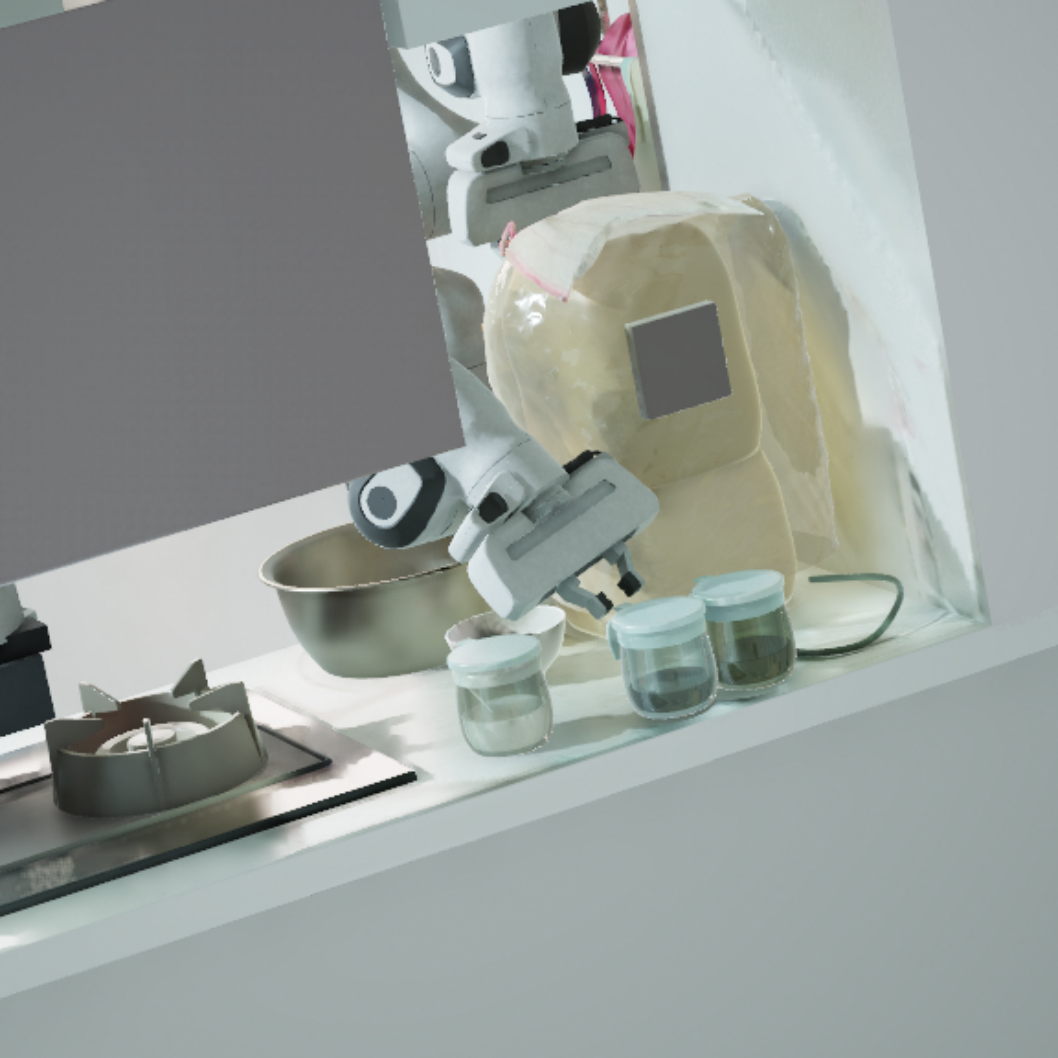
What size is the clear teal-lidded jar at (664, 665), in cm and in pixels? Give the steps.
Physical size ≈ 11.6 cm
Endpoints: (651, 598), (674, 717)
Size in the image = √((674 − 651)² + (717 − 598)²) = 121 px
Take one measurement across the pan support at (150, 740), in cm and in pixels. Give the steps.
Physical size ≈ 19.1 cm
Endpoints: (49, 761), (253, 719)
Size in the image = √((253 − 49)² + (761 − 719)²) = 208 px
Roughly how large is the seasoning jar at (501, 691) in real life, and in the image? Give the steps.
Physical size ≈ 11.3 cm
Endpoints: (492, 637), (512, 754)
Size in the image = √((512 − 492)² + (754 − 637)²) = 119 px
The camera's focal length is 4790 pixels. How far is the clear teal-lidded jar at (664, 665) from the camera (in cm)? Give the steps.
Distance from the camera = focal length × physical size ÷ size in the image = 4790 × 11.6 ÷ 121 = 459.2 cm
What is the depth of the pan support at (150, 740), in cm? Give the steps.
Distance from the camera = focal length × physical size ÷ size in the image = 4790 × 19.1 ÷ 208 = 439.9 cm
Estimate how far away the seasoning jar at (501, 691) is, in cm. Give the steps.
Distance from the camera = focal length × physical size ÷ size in the image = 4790 × 11.3 ÷ 119 = 454.8 cm
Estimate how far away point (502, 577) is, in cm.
437.3
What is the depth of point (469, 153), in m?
4.794
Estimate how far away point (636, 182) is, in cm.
488.1
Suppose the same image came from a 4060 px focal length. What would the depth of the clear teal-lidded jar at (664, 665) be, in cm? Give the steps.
Distance from the camera = focal length × physical size ÷ size in the image = 4060 × 11.6 ÷ 121 = 389.2 cm
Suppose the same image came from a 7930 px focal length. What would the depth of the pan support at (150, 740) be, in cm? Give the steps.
Distance from the camera = focal length × physical size ÷ size in the image = 7930 × 19.1 ÷ 208 = 728.2 cm
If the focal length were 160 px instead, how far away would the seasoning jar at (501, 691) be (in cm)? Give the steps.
Distance from the camera = focal length × physical size ÷ size in the image = 160 × 11.3 ÷ 119 = 15.2 cm
